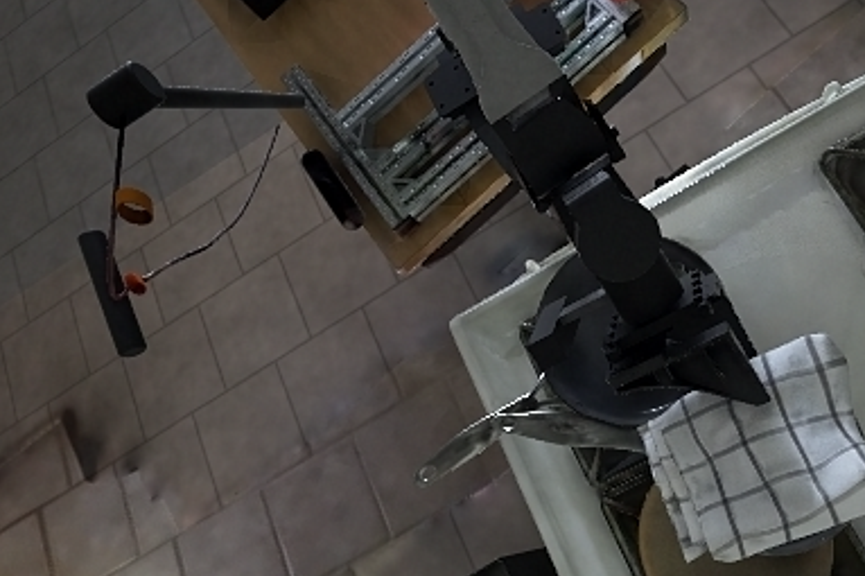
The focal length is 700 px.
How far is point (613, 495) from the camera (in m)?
0.77
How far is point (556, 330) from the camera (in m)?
0.57
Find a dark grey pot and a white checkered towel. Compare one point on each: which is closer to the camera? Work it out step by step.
Dark grey pot: at (572, 425), depth ≈ 65.3 cm
White checkered towel: at (746, 484), depth ≈ 57.5 cm
Comparison: 57.5 < 65.3
Answer: white checkered towel
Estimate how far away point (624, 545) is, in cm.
75.5
